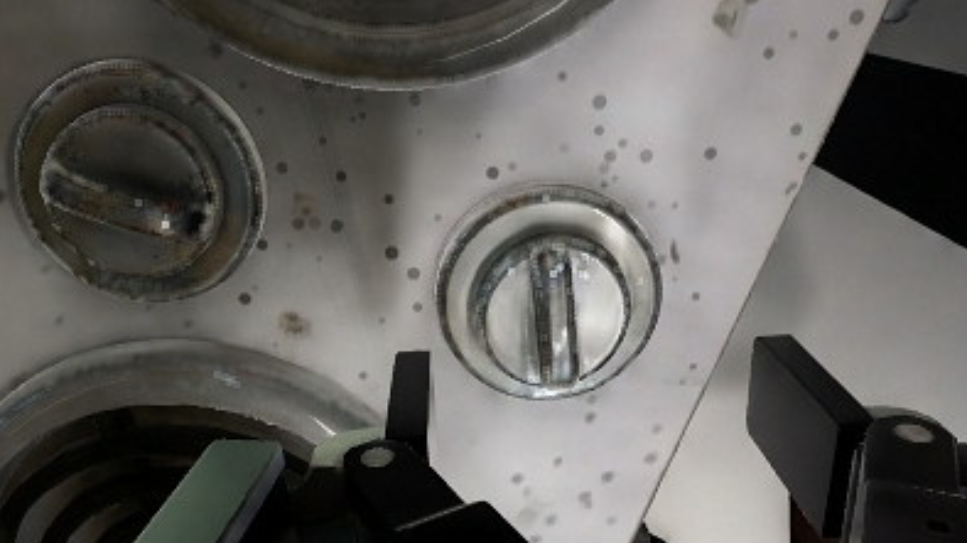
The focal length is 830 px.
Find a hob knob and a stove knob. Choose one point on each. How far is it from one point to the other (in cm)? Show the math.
Hob knob: at (116, 212), depth ≈ 16.5 cm
Stove knob: at (555, 325), depth ≈ 17.8 cm
Offset in the image plane ≈ 9.2 cm
Depth offset = 17.8 - 16.5 = 1.3 cm
Straight-line distance = √(offset in the image plane² + depth offset²) = √(9.2² + 1.3²) = 9.3 cm
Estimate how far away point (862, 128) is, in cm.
49.9
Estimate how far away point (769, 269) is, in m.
0.801
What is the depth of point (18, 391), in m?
0.198
